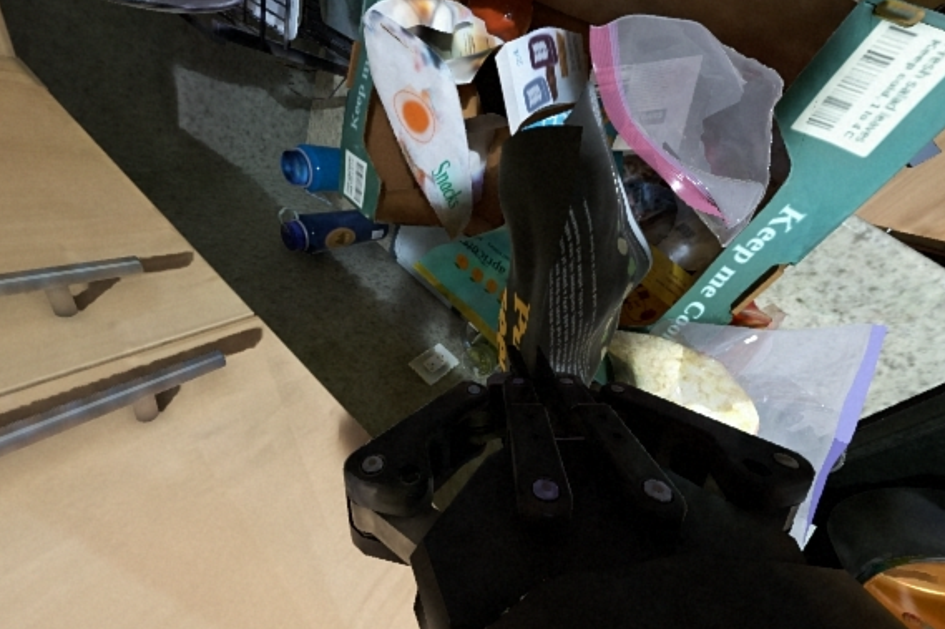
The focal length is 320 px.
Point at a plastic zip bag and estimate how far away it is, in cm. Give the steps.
Position in the image: (701, 151)
Edges: (618, 18), (768, 179)
Size in the image = sqrt((768 - 618)^2 + (179 - 18)^2) = 220 px
Actual size: about 26.9 cm
Depth = focal length * actual size / size in the image = 320 * 26.9 / 220 = 39.1 cm
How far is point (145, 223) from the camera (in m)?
0.28
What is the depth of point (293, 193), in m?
0.95
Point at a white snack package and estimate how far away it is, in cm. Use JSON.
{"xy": [424, 98], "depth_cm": 39.1}
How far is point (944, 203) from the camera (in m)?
0.94
